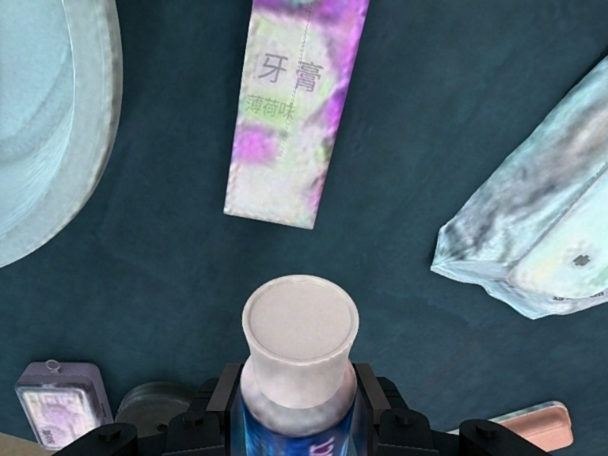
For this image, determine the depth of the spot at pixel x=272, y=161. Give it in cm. 23.8 cm
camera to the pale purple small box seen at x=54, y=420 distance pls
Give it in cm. 37.2 cm
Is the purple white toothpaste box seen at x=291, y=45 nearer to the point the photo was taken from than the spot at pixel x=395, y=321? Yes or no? Yes
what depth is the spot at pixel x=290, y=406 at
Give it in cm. 11.5 cm
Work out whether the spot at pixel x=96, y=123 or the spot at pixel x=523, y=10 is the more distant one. The spot at pixel x=523, y=10
